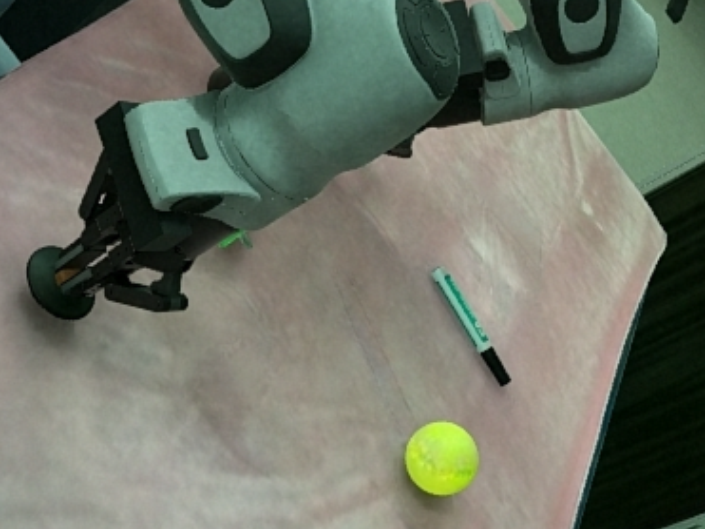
Between the yellow ball @ (441, 470) and the marker pen @ (479, 341), which is at greater depth? Tell me briefly.
The marker pen is further.

Depth estimate for point (221, 59), please. (in mm) Tell me briefly.
Its depth is about 694 mm.

In terms of depth, which comes first from the camera: point (263, 177) or point (464, 478)? Tell me briefly.
Point (263, 177).

How far does the camera sit from point (276, 143), in mm? Tell me briefly.
That's 704 mm.

Tell me how far into the scene point (287, 120) sits, measured from the camera. (in mm) Tell me briefly.
Looks like 692 mm.

How far from the camera would you say point (483, 44) is, in mm? Tell me briefly.
Depth: 1114 mm.

